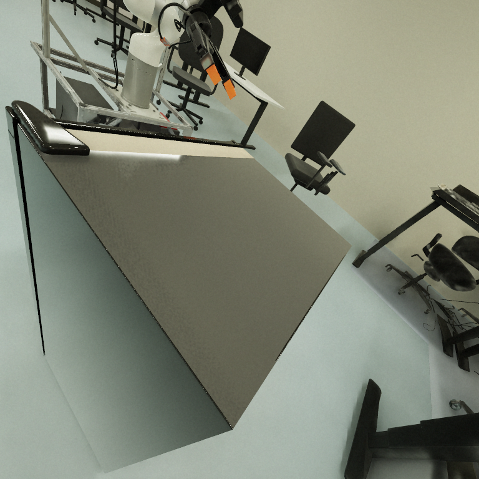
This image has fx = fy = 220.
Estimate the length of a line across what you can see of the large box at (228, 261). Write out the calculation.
Physical span ≈ 67.0 cm
Edge pixels: (31, 291), (349, 243)
Apparent span = √((349 - 31)² + (291 - 243)²) = 322 px
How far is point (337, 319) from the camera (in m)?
1.651
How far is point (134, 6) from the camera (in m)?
0.781
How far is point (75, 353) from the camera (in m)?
0.412
